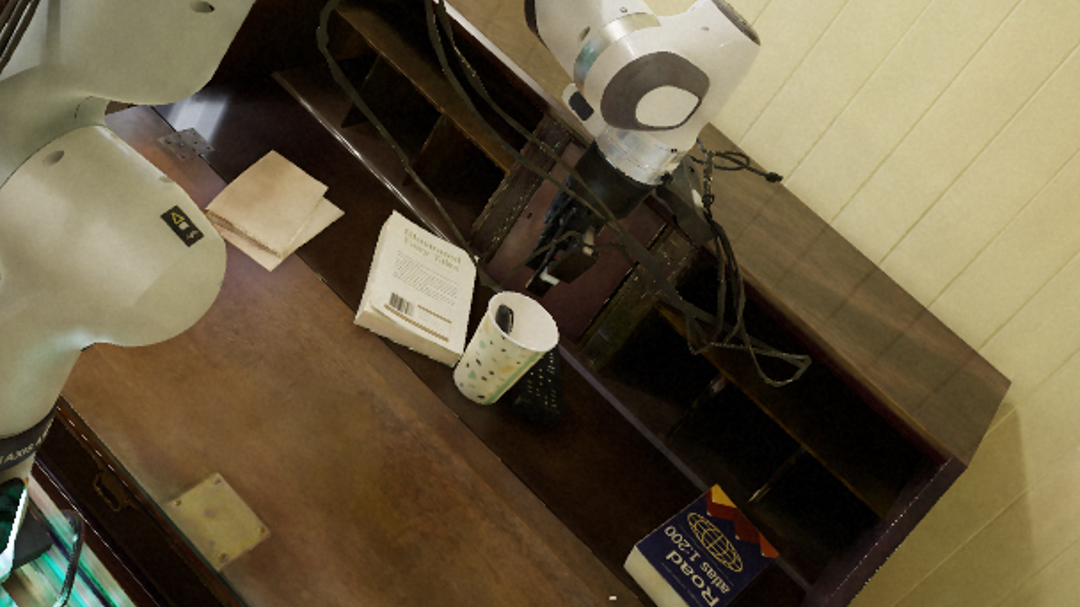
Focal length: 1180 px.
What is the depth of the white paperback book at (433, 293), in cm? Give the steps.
Real span: about 13.0 cm
Edges: (371, 266), (470, 310)
Span in pixels = sqrt((470 - 371)^2 + (310 - 266)^2) = 108 px
Distance from the camera = focal length * real span / span in pixels = 1180 * 13.0 / 108 = 142.0 cm
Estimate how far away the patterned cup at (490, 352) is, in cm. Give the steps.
Real span: about 13.1 cm
Edges: (456, 384), (541, 305)
Span in pixels = sqrt((541 - 456)^2 + (384 - 305)^2) = 116 px
Distance from the camera = focal length * real span / span in pixels = 1180 * 13.1 / 116 = 133.3 cm
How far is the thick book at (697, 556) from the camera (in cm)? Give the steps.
Real span: about 11.2 cm
Edges: (666, 521), (737, 602)
Span in pixels = sqrt((737 - 666)^2 + (602 - 521)^2) = 108 px
Distance from the camera = focal length * real span / span in pixels = 1180 * 11.2 / 108 = 122.4 cm
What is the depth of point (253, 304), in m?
1.293
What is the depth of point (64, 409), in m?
1.119
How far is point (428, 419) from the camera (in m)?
1.288
